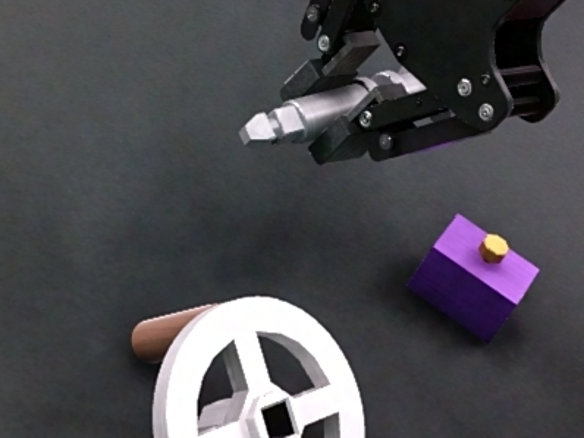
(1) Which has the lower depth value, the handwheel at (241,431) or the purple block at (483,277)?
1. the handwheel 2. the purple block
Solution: 1
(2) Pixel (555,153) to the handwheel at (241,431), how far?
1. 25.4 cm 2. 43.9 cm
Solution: 1
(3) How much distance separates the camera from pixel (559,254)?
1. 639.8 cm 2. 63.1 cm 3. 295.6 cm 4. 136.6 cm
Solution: 2
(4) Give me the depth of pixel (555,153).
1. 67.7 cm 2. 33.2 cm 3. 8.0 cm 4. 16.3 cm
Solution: 1
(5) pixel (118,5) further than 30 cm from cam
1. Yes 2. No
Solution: 1
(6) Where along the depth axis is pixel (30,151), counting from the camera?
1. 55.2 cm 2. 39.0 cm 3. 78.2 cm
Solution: 1
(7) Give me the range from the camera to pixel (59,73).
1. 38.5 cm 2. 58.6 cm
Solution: 2
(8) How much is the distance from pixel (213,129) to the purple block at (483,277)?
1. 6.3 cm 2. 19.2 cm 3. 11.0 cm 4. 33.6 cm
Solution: 3
